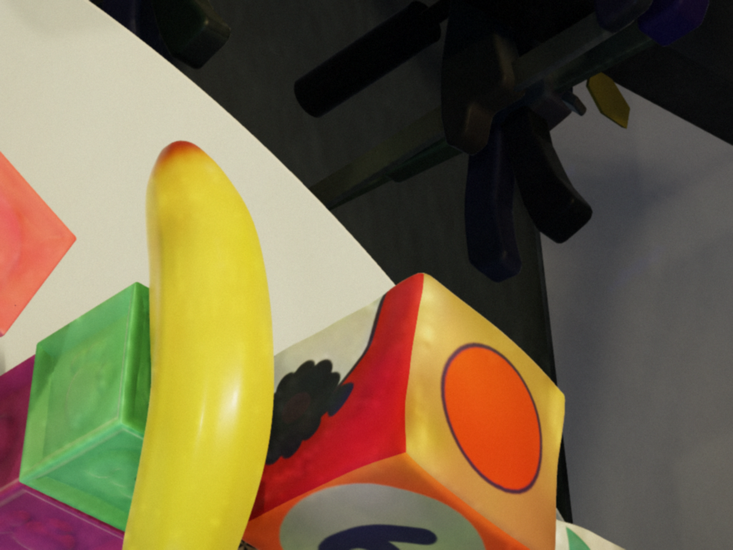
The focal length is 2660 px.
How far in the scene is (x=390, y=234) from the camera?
2386 millimetres

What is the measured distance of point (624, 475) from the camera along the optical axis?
2.366 meters

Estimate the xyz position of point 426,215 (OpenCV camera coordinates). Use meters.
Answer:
(0.055, -0.055, 2.437)

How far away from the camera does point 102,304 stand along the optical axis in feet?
2.831

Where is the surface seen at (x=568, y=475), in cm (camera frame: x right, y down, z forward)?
(18.3, 18.2, 241.6)

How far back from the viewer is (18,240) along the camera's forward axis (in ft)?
2.704

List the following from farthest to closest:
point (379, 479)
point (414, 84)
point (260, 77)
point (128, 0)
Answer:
point (414, 84) → point (260, 77) → point (128, 0) → point (379, 479)

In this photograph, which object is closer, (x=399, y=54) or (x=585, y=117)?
(x=399, y=54)

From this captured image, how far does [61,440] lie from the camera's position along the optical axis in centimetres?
85.3

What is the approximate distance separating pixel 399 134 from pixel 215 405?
545mm

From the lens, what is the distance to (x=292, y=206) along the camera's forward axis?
109.9cm

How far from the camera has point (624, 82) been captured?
1341 millimetres

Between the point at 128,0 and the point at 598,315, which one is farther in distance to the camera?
the point at 598,315

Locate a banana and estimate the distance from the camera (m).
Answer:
(195,454), 0.800 m

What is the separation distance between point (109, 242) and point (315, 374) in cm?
15.6

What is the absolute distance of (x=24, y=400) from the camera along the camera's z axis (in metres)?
0.888

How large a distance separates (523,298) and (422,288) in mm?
1624

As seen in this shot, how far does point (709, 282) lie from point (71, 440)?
156.8cm
